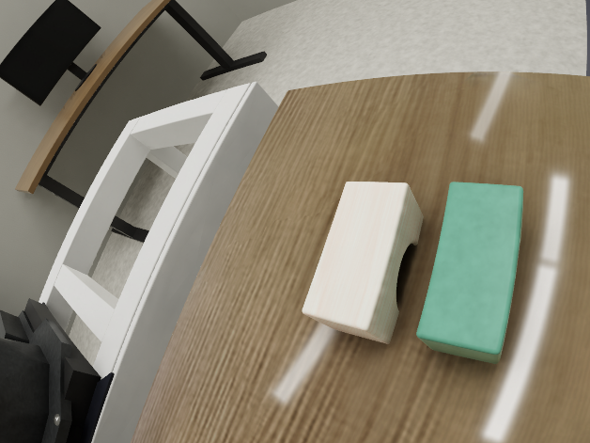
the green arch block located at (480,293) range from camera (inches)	4
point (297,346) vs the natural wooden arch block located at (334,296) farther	point (297,346)
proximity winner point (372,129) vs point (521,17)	point (372,129)
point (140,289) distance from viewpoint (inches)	9
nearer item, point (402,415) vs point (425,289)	point (402,415)
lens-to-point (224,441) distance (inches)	6
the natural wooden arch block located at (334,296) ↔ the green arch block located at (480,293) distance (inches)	2
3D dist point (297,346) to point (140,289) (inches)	5
